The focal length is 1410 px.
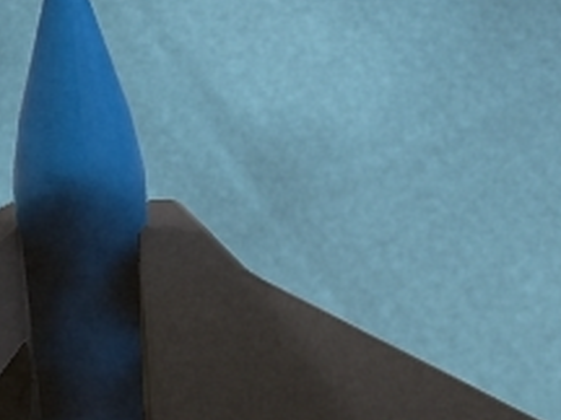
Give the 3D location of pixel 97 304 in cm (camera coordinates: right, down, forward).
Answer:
(-1.4, 0.7, 11.1)

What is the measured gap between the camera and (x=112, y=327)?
114 millimetres

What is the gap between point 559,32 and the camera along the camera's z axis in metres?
0.344

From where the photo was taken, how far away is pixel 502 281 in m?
0.326

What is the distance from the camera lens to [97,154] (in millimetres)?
102

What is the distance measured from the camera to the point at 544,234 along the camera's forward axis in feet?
1.083

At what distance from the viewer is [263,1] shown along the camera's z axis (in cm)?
34.2

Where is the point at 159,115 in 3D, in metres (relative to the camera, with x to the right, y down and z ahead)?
(-0.029, -0.022, 0.333)

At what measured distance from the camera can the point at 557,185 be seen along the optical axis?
1.094 feet

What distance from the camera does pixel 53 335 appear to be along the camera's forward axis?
11.4 cm

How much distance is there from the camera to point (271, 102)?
1.100ft

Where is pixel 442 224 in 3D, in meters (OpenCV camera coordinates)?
(0.037, 0.003, 0.329)
